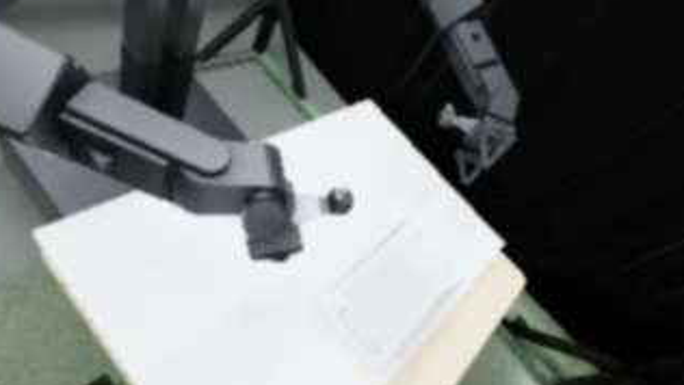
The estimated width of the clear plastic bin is 18.0cm.
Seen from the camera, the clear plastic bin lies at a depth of 81.2cm.
